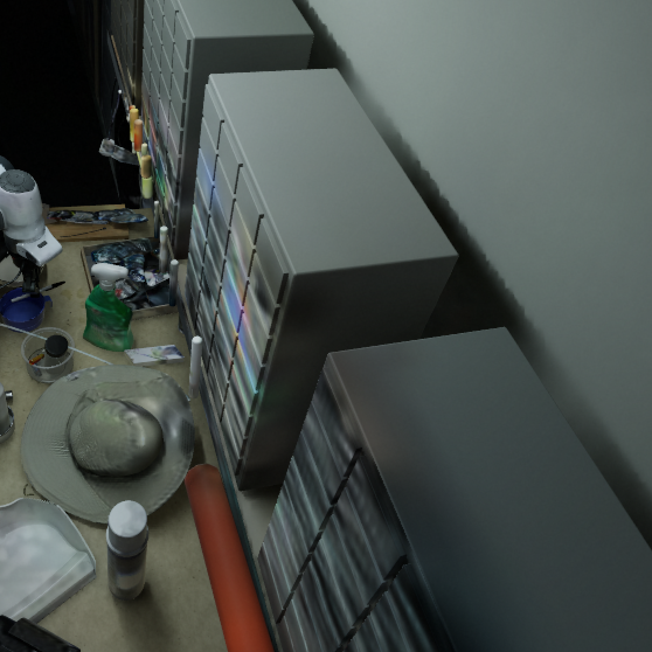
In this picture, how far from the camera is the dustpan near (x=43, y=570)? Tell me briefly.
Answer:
Approximately 133.3 cm.
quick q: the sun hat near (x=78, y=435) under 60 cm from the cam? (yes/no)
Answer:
no
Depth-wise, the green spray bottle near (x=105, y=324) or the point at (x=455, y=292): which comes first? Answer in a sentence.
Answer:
That would be the point at (x=455, y=292).
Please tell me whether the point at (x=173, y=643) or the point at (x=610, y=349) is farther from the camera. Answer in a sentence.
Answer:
The point at (x=173, y=643) is farther.
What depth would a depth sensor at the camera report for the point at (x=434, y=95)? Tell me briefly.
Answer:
82.0 cm, roughly.
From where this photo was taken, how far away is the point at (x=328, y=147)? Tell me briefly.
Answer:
74.8 cm.
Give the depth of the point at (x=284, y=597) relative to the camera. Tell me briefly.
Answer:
77.1 cm, roughly.
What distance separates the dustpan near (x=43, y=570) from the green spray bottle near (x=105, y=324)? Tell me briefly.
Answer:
~52.5 cm
